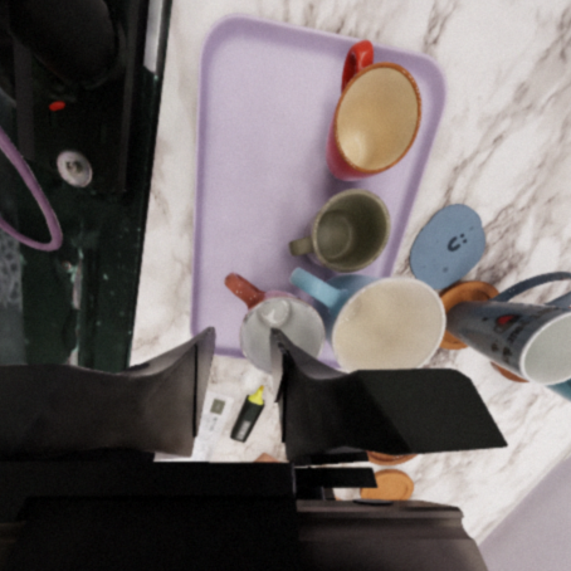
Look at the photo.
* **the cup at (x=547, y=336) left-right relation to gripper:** right
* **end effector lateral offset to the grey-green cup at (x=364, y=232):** right: 114 millimetres
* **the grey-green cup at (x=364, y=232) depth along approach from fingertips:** 110 millimetres
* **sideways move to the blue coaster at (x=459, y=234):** right: 233 millimetres
